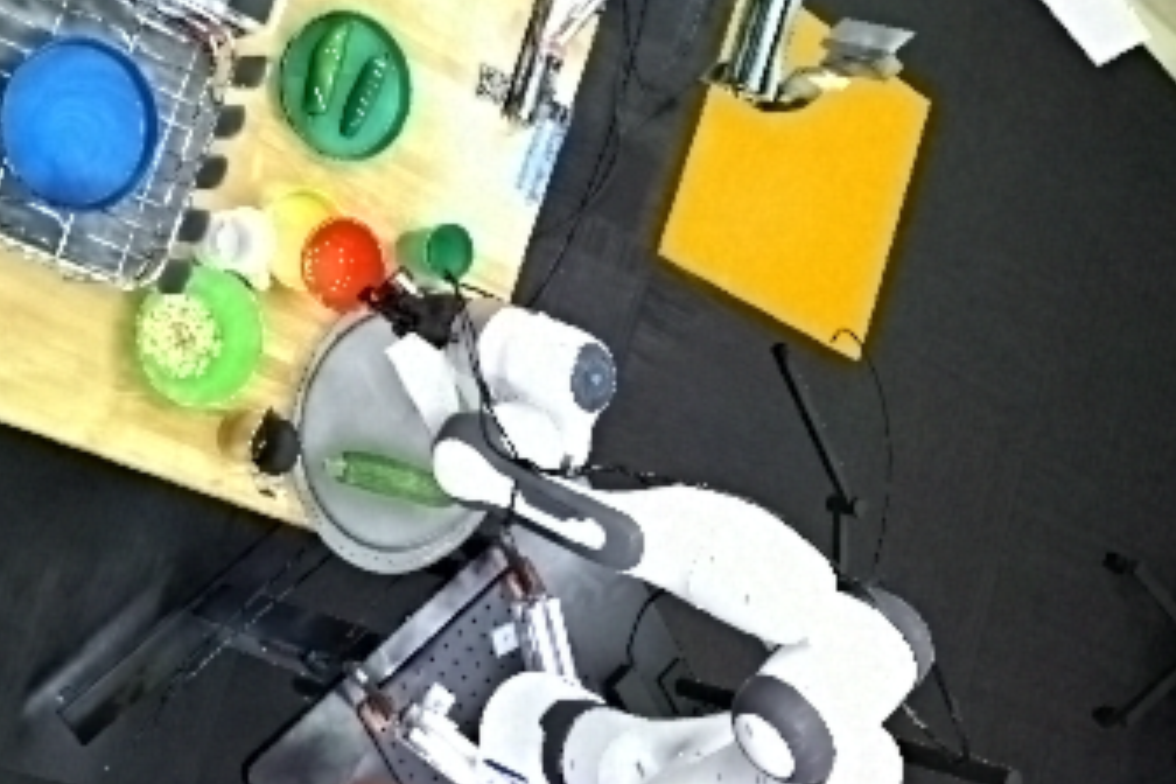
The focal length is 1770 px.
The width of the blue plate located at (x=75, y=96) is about 0.19 m.
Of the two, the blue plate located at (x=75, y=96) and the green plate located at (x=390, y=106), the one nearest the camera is the blue plate.
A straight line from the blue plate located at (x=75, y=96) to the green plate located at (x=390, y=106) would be 0.46 m long.
